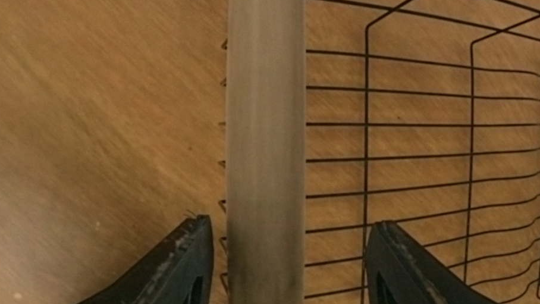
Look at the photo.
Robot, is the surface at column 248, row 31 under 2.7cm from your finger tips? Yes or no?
No.
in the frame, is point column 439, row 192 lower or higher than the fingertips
Higher.
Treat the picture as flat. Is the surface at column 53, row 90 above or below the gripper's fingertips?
Above.
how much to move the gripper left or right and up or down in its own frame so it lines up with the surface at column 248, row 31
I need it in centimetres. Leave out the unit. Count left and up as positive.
[+0.9, +4.6]
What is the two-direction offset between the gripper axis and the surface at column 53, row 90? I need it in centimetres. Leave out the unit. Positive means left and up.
[+16.7, -3.1]
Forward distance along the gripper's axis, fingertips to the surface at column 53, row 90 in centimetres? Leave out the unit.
15.6
